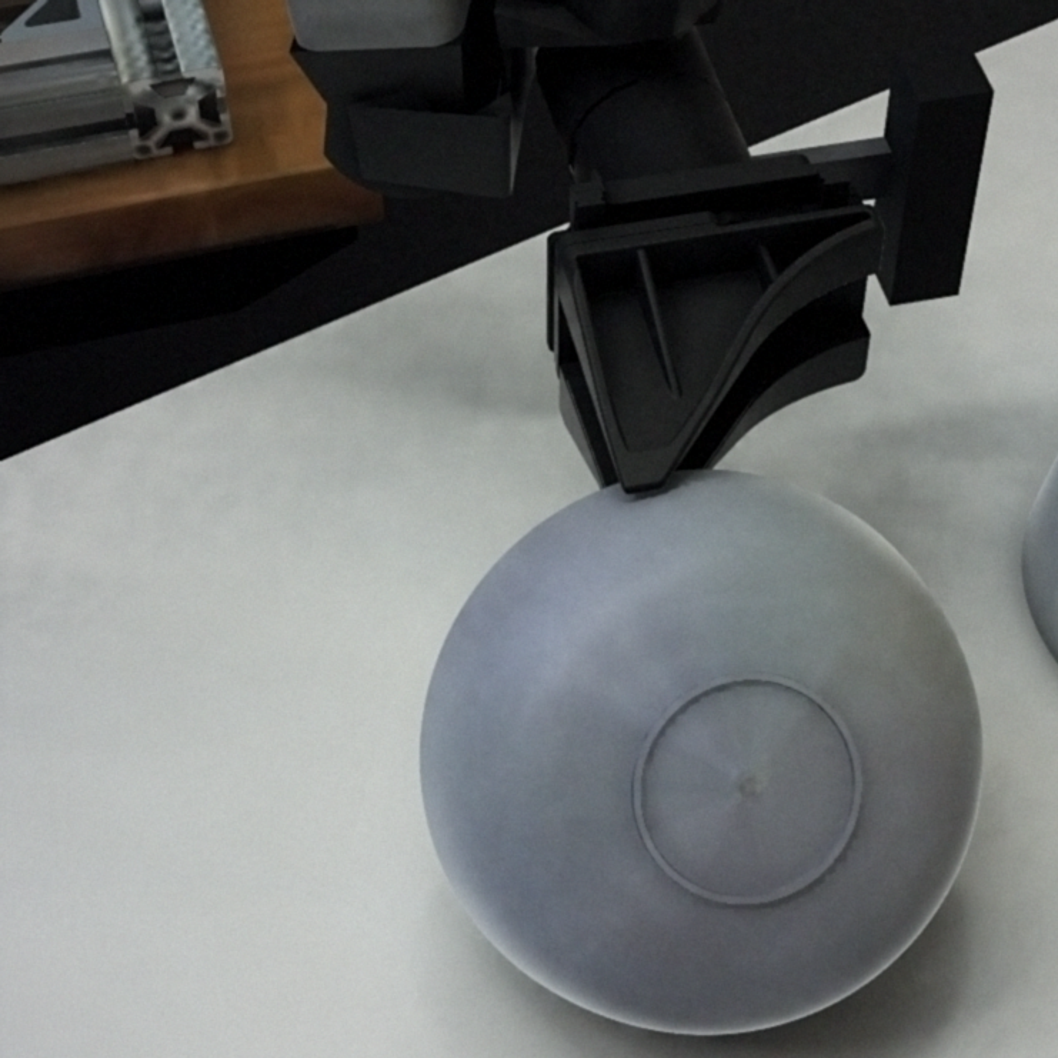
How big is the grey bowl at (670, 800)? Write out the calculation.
Actual span ~ 16.2 cm
Opposite edges: (502, 954), (901, 555)
Span in the image = sqrt((901 - 502)**2 + (954 - 555)**2) = 564 px
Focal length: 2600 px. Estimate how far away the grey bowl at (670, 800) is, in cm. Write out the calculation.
Depth = focal length * actual span / span in the image = 2600 * 16.2 / 564 = 74.7 cm
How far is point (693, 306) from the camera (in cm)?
79.3
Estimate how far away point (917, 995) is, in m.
0.806
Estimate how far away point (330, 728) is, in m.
0.863
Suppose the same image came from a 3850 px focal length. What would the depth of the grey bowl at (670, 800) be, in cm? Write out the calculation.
Depth = focal length * actual span / span in the image = 3850 * 16.2 / 564 = 110.6 cm
